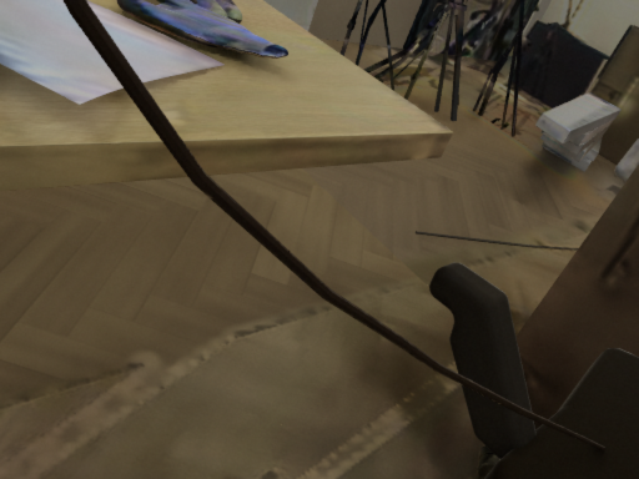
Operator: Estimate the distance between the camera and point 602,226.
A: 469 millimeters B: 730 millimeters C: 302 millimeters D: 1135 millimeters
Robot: D
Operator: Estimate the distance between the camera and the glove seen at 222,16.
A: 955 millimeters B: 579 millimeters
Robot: B
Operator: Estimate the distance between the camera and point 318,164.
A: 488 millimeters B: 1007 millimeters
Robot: A
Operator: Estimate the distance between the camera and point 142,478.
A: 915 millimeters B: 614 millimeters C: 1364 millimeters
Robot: A
